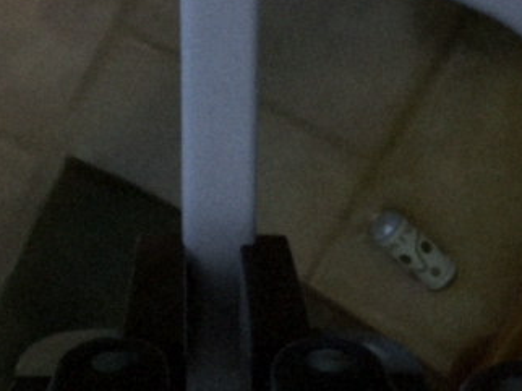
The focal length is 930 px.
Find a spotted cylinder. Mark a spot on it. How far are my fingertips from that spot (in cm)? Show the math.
Where the fingertips would meet: pixel (213, 297), depth ~ 14.0 cm
Spotted cylinder: pixel (399, 231), depth ~ 95.2 cm
Ahead = object depth - fingertip depth = 95.2 - 14.0 = 81.2 cm
Right of the fingertips ~ 20.3 cm
Down from the fingertips ~ 7.8 cm
Total distance = sqrt(ahead**2 + right**2 + down**2) = sqrt(81.2**2 + 20.3**2 + 7.8**2) = 84.1 cm
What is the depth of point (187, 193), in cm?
13.0
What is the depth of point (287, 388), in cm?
8.9
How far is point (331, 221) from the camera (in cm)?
98.7
